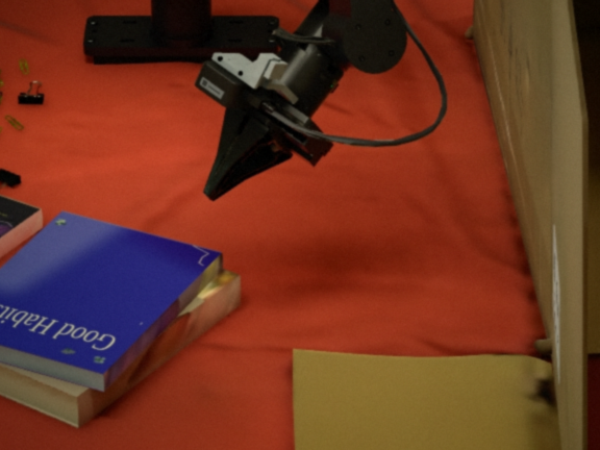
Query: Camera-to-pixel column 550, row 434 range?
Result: about 2.54 m
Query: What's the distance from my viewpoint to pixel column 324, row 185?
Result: about 2.90 m
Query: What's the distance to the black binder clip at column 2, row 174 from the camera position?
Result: about 2.90 m
